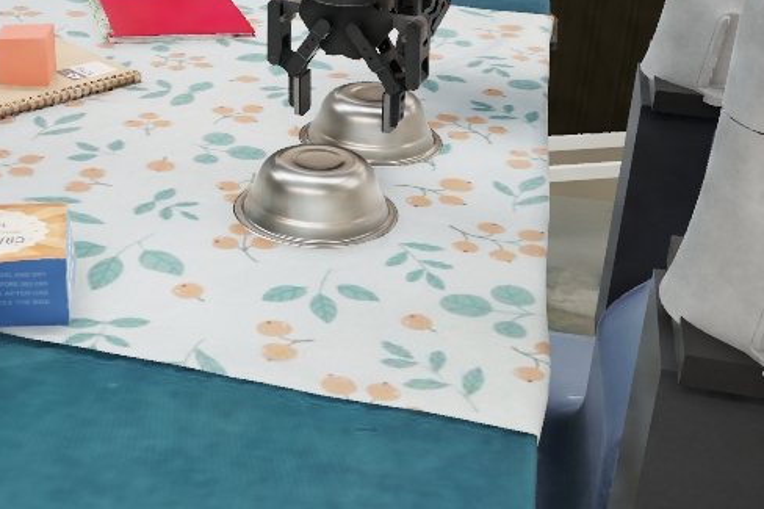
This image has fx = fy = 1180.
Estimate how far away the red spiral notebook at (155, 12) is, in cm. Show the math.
True size: about 17.4 cm
Edges: (94, 15), (237, 9)
Apparent size = sqrt((237 - 94)^2 + (15 - 9)^2) = 143 px
Distance from the camera = focal length * true size / apparent size = 1180 * 17.4 / 143 = 143.6 cm
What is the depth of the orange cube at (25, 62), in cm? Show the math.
True size: about 6.5 cm
Edges: (25, 23), (25, 85)
Apparent size = 85 - 23 = 62 px
Distance from the camera = focal length * true size / apparent size = 1180 * 6.5 / 62 = 123.7 cm
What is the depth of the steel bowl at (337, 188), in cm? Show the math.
True size: about 12.1 cm
Edges: (245, 189), (392, 202)
Apparent size = sqrt((392 - 245)^2 + (202 - 189)^2) = 148 px
Distance from the camera = focal length * true size / apparent size = 1180 * 12.1 / 148 = 96.5 cm
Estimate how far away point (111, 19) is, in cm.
137.3
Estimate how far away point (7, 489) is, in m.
0.635
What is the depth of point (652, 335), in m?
0.835
